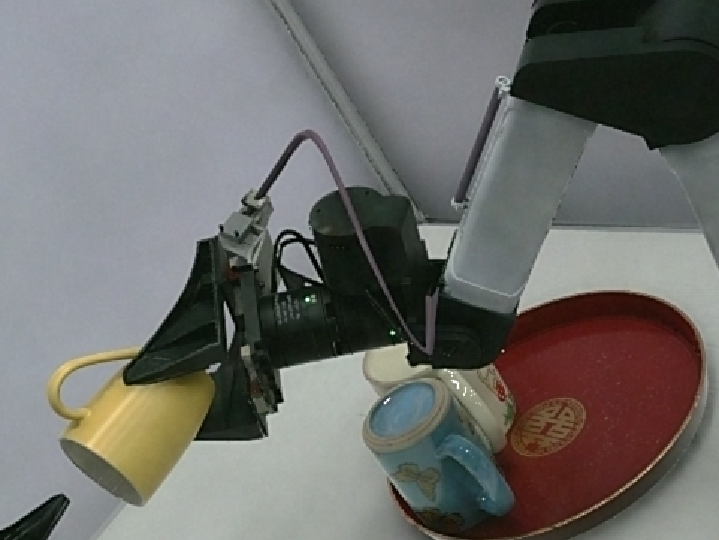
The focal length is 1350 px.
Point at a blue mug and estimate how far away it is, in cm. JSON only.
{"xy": [447, 446], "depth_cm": 111.3}
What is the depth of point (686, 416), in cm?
112.6
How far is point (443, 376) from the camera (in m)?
1.179
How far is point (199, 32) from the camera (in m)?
1.517
